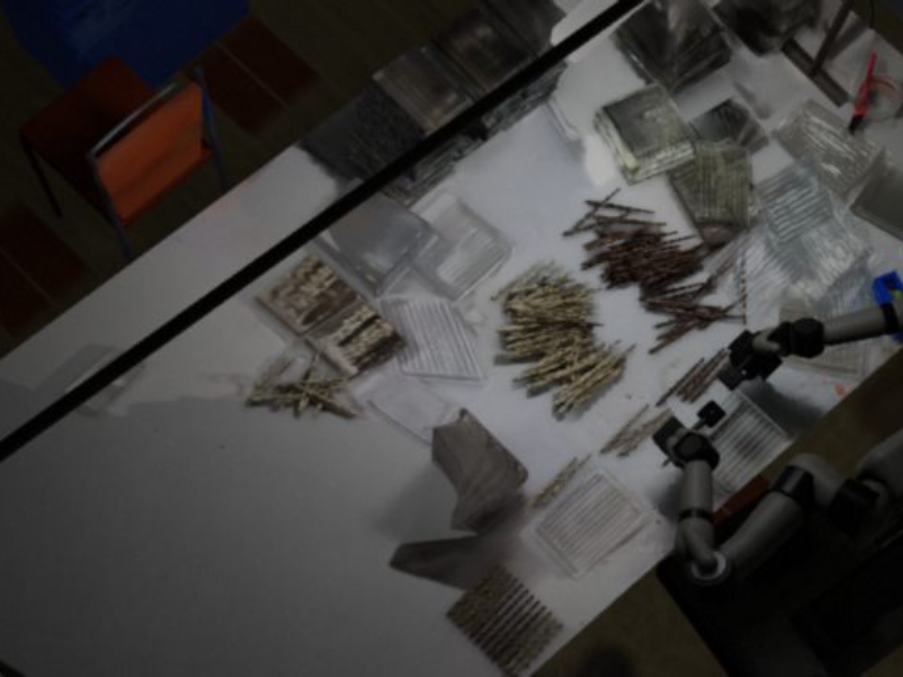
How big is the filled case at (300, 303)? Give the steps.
True span ≈ 16.7 cm
Edge pixels: (276, 322), (337, 275)
Apparent span = √((337 − 276)² + (322 − 275)²) = 77 px
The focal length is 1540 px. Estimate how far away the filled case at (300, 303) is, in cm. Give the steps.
Depth = focal length × true span ÷ apparent span = 1540 × 16.7 ÷ 77 = 334.0 cm
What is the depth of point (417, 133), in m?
3.174
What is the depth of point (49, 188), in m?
4.026
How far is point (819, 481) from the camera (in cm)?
275.5
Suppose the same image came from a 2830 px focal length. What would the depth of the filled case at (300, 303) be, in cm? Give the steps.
Depth = focal length × true span ÷ apparent span = 2830 × 16.7 ÷ 77 = 613.8 cm
